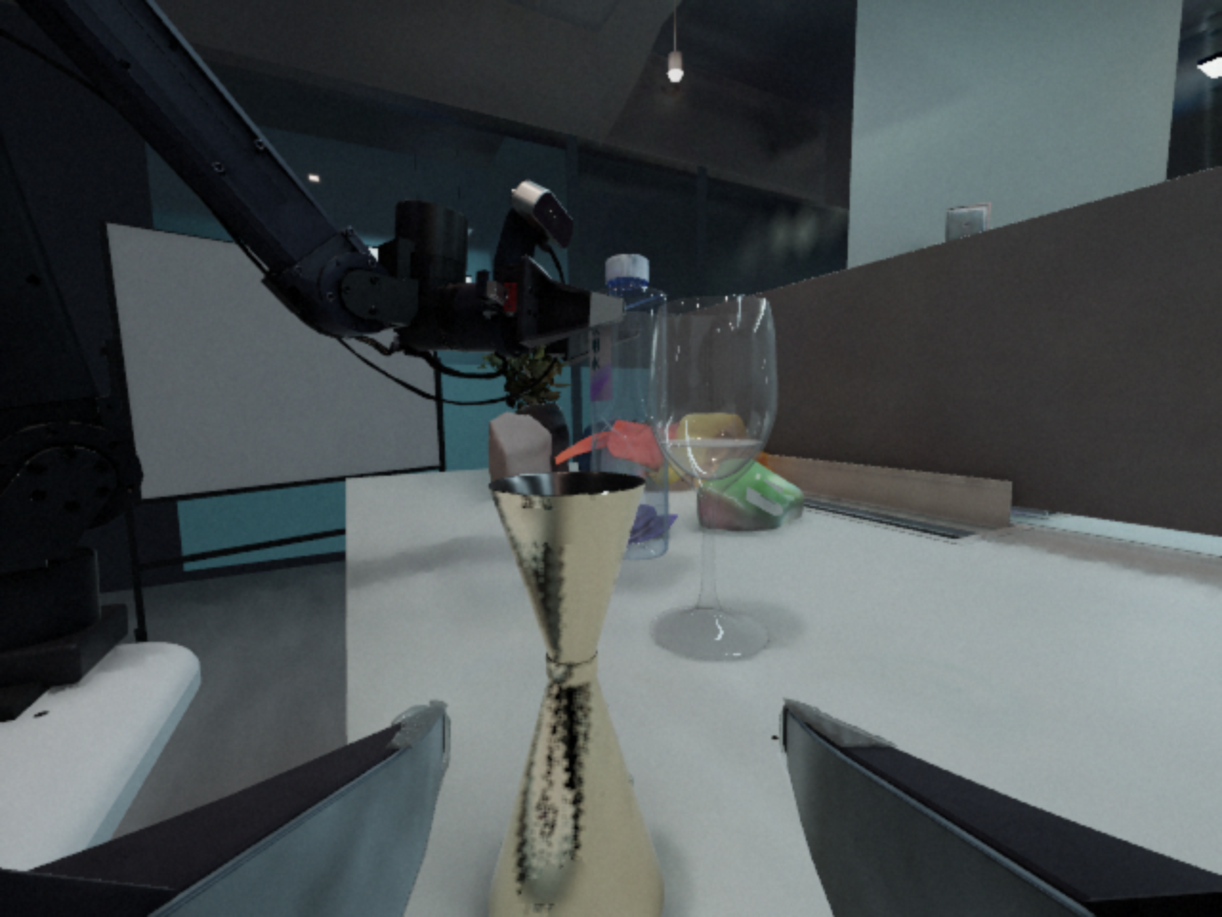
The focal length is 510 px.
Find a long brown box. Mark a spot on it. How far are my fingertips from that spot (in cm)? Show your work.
Where the fingertips would meet: pixel (609, 745), depth ≈ 9.4 cm
Long brown box: pixel (856, 488), depth ≈ 74.4 cm
Ahead = object depth − fingertip depth = 74.4 − 9.4 = 65.0 cm
Right of the fingertips ≈ 35.5 cm
Down from the fingertips ≈ -0.9 cm
Distance = √(ahead² + right² + down²) = √(65.0² + 35.5² + (-0.9)²) = 74.1 cm
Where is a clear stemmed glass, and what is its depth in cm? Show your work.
Pixel: (701, 341)
Opposite edges: (712, 296), (712, 659)
Size in the image = 659 − 296 = 363 px
Real size ≈ 20.2 cm
Distance from the camera = focal length × real size ÷ size in the image = 510 × 20.2 ÷ 363 = 28.4 cm
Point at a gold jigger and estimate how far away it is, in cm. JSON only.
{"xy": [589, 828], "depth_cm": 13.7}
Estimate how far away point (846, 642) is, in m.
0.310
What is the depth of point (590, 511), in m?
0.124
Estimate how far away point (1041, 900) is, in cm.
4.1
